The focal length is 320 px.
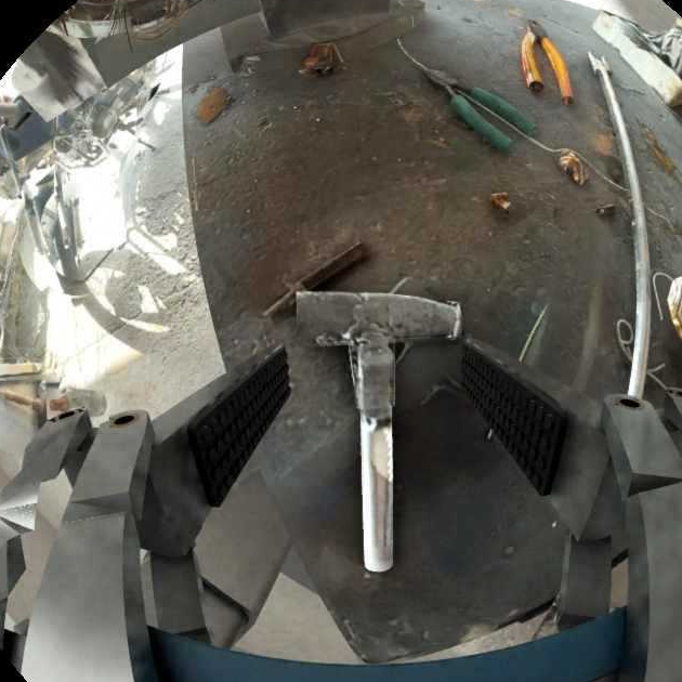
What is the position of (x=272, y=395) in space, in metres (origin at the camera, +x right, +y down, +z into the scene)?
(-0.023, 0.018, 0.106)

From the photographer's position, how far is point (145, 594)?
0.617 feet

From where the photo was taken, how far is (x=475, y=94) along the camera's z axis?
0.217m

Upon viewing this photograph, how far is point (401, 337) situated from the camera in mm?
184

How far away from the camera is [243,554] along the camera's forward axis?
32.3 cm

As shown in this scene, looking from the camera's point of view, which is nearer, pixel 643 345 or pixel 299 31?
pixel 643 345

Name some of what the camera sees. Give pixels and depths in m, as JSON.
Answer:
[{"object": "long metal rod", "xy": [639, 230], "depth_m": 0.179}, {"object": "steel hammer", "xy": [352, 313], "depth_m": 0.186}, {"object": "green handled wire cutters", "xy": [432, 77], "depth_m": 0.223}, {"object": "orange handled pliers", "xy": [527, 44], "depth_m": 0.220}]

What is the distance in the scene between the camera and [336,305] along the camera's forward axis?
0.187 meters

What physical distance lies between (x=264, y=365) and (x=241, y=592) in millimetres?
316

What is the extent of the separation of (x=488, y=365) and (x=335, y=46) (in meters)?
0.331

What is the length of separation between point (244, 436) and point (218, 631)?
0.943ft

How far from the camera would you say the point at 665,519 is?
14mm

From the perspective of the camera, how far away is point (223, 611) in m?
0.227

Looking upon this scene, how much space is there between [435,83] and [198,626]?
0.358 metres

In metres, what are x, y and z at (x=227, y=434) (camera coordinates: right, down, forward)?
(-0.026, 0.021, 0.068)

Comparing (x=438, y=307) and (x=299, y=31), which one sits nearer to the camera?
(x=438, y=307)

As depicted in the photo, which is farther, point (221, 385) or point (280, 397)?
point (280, 397)

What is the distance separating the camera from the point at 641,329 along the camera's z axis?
6.65 inches
